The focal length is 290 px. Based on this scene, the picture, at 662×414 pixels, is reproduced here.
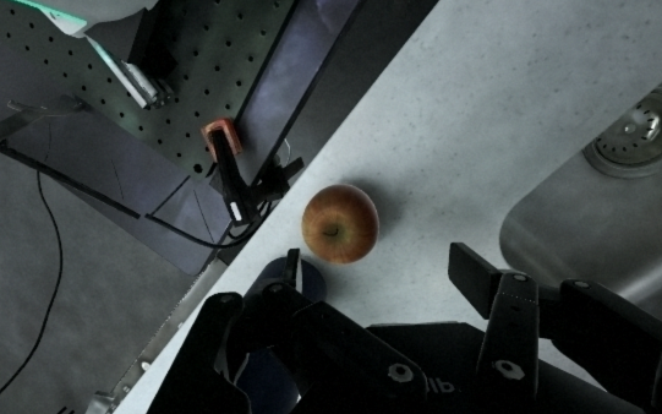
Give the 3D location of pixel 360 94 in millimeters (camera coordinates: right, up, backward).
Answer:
(105, 410, -1051)

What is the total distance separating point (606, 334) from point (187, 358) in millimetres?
137

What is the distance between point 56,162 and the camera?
1.154ft

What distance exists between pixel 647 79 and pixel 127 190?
19.27 inches

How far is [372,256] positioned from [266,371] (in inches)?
5.51

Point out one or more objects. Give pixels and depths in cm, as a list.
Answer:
- red apple (351, 225): 21.6 cm

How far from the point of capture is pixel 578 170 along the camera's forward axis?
36.4 centimetres

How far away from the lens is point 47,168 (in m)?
0.213

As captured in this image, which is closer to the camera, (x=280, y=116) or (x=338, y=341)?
(x=338, y=341)

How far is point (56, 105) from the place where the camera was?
296 mm

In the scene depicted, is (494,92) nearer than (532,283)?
No

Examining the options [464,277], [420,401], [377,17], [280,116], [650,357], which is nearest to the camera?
[420,401]

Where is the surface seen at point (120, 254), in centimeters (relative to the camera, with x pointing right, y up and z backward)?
(-111.3, -24.5, -150.0)

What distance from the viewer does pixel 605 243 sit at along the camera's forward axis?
1.265ft

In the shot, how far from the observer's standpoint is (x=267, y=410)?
160mm

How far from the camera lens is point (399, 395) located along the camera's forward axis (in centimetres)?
6.6

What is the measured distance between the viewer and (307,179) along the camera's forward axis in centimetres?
26.6

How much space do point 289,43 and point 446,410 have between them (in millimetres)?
286
